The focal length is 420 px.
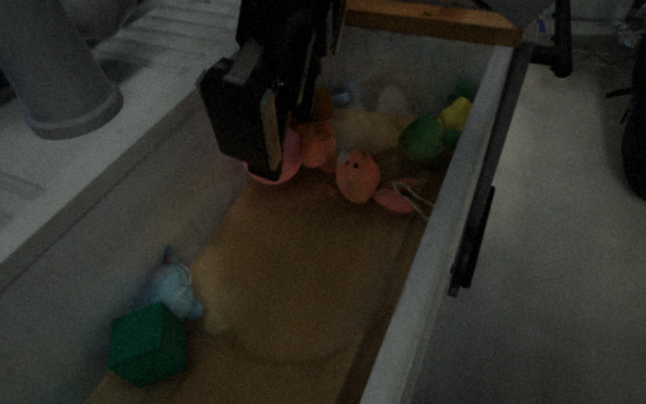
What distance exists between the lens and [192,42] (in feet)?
0.924

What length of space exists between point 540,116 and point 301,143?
0.990 m

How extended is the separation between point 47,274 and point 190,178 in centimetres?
9.7

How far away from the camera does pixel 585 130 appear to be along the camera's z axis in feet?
3.389

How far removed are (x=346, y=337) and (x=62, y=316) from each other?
141mm

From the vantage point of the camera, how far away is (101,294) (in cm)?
22.1

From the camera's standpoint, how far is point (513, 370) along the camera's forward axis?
66.8 centimetres

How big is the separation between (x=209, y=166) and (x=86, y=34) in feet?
0.327

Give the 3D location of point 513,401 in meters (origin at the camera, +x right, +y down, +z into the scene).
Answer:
(0.290, 0.305, 0.638)

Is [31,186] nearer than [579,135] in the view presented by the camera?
Yes

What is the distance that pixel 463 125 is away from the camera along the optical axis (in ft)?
0.917

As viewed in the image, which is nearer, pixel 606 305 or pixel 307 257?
pixel 307 257

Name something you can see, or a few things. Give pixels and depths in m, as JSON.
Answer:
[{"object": "green block", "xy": [140, 334], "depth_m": 0.219}, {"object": "green plush", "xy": [428, 130], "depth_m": 0.273}, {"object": "light blue plush", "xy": [170, 290], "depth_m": 0.243}]

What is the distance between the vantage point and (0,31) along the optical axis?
0.182 m

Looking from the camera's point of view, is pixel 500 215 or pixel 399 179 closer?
pixel 399 179

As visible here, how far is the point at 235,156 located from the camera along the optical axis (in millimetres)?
218

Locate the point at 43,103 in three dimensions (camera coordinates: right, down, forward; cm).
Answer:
(-13.9, -4.9, 20.7)

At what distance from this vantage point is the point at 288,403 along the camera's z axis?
207mm
